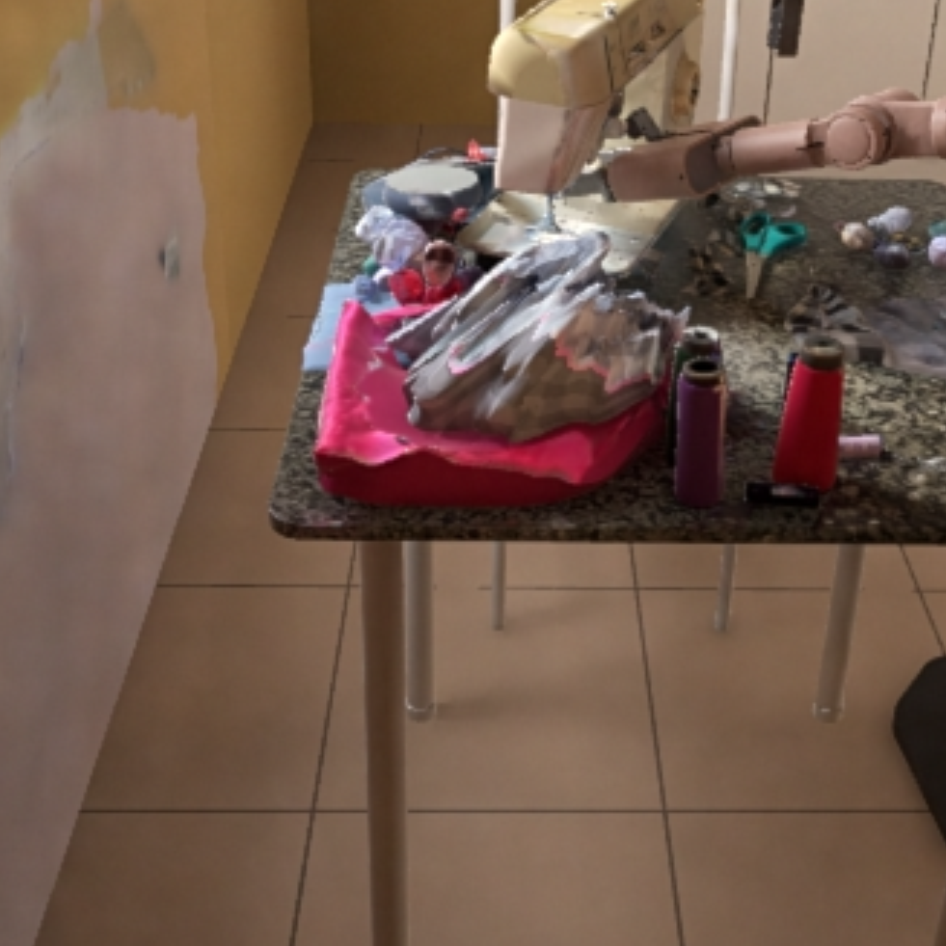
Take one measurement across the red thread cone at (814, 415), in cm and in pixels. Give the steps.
True span: about 12.1 cm
Edge pixels: (801, 485), (830, 338)
Span in the image = sqrt((830 - 801)^2 + (485 - 338)^2) = 150 px
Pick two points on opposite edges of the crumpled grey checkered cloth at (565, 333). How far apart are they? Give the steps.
True span: about 22.2 cm
Edge pixels: (405, 379), (659, 307)
Span in the image = sqrt((659 - 405)^2 + (379 - 307)^2) = 264 px
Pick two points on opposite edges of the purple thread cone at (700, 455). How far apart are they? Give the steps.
True span: about 11.8 cm
Edge pixels: (700, 359), (700, 509)
Span in the image = 509 - 359 = 150 px
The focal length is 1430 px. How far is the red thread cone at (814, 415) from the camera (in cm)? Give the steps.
Distance = focal length * true span / span in the image = 1430 * 12.1 / 150 = 115.4 cm
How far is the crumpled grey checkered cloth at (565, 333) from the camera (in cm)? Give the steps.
Distance = focal length * true span / span in the image = 1430 * 22.2 / 264 = 120.2 cm
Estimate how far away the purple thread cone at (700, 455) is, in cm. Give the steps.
Distance = focal length * true span / span in the image = 1430 * 11.8 / 150 = 112.5 cm
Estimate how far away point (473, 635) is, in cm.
213.0
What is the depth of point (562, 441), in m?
1.115
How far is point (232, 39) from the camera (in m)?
2.812
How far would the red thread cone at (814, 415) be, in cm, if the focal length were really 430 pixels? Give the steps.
Distance = focal length * true span / span in the image = 430 * 12.1 / 150 = 34.7 cm
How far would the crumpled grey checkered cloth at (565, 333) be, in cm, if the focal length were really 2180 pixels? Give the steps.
Distance = focal length * true span / span in the image = 2180 * 22.2 / 264 = 183.3 cm
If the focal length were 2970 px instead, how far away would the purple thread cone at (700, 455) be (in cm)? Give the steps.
Distance = focal length * true span / span in the image = 2970 * 11.8 / 150 = 233.6 cm
